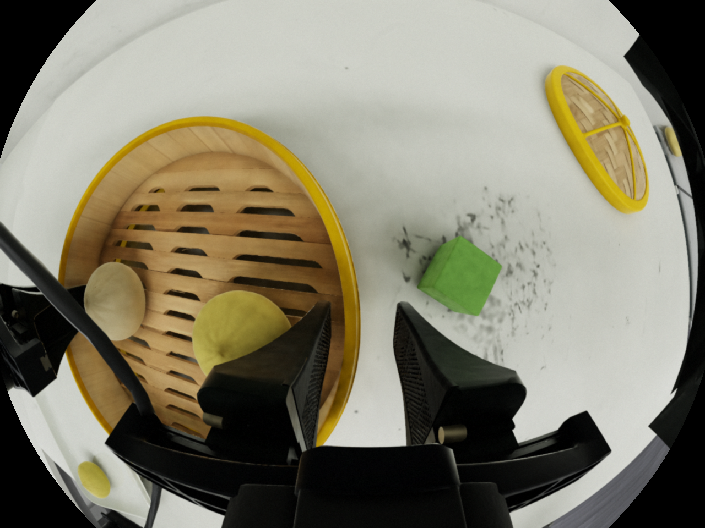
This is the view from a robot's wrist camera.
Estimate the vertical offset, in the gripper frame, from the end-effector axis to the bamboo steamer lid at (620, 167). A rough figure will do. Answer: up by 0.11 metres
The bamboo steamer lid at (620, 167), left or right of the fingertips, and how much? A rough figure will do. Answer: right by 0.29 metres
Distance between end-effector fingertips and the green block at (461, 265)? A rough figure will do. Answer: about 0.06 metres
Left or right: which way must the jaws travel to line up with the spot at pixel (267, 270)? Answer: left
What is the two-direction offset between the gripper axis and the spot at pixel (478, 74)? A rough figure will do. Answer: right by 0.12 metres, then up by 0.18 metres
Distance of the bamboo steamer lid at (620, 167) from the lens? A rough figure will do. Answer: about 0.15 metres
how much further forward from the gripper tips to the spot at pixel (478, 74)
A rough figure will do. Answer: about 0.15 metres
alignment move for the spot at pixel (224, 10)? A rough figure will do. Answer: left by 0.19 metres, then up by 0.33 metres
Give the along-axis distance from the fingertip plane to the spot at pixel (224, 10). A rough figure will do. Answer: about 0.21 metres
